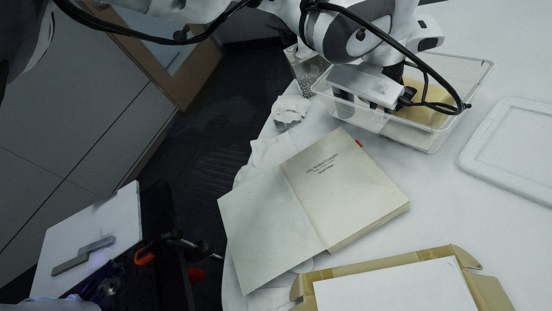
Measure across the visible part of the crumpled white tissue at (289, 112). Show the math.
Physical span ≈ 10.2 cm
Edge pixels: (271, 112), (304, 112)
Span in pixels = 304 - 271 = 33 px
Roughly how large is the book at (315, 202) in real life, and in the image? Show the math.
Physical span ≈ 36.3 cm
Edge pixels: (231, 252), (378, 165)
Span in pixels = √((378 - 231)² + (252 - 165)²) = 171 px
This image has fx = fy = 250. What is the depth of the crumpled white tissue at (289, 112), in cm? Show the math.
Distance from the camera = focal length × physical span / span in pixels = 250 × 10.2 / 33 = 77.3 cm
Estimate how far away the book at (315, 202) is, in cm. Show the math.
Distance from the camera = focal length × physical span / span in pixels = 250 × 36.3 / 171 = 53.1 cm
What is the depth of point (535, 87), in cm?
54.0
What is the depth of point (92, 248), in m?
0.550
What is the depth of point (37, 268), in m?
0.599
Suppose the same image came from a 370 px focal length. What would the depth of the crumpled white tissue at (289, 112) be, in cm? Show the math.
Distance from the camera = focal length × physical span / span in pixels = 370 × 10.2 / 33 = 114.4 cm
